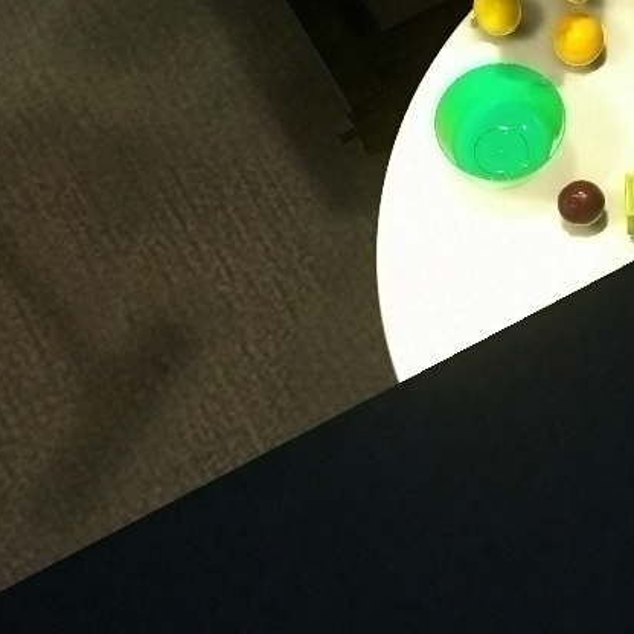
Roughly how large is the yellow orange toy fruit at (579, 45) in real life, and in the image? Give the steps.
Real size: about 6.2 cm
Edges: (579, 12), (579, 65)
Size in pixels = 65 - 12 = 53 px
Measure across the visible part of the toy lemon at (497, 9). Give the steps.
Real size: about 5.5 cm
Edges: (474, 9), (520, 9)
Size in pixels = 520 - 474 = 46 px
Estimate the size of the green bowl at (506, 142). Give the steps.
Real size: about 14.9 cm
Edges: (455, 168), (546, 77)
Size in pixels = sqrt((546 - 455)^2 + (168 - 77)^2) = 129 px
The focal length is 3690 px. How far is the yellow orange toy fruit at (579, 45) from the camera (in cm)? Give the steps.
Distance from the camera = focal length * real size / size in pixels = 3690 * 6.2 / 53 = 431.7 cm
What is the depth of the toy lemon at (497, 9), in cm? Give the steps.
Distance from the camera = focal length * real size / size in pixels = 3690 * 5.5 / 46 = 441.2 cm
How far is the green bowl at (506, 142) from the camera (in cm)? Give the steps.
Distance from the camera = focal length * real size / size in pixels = 3690 * 14.9 / 129 = 426.2 cm
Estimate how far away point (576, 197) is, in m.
4.206
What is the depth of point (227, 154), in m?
5.130
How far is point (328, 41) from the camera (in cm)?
508.6
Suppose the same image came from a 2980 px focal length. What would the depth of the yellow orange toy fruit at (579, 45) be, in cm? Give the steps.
Distance from the camera = focal length * real size / size in pixels = 2980 * 6.2 / 53 = 348.6 cm
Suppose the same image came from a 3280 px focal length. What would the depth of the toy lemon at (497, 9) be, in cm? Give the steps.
Distance from the camera = focal length * real size / size in pixels = 3280 * 5.5 / 46 = 392.2 cm
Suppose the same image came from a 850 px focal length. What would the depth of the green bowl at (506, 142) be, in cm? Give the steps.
Distance from the camera = focal length * real size / size in pixels = 850 * 14.9 / 129 = 98.2 cm
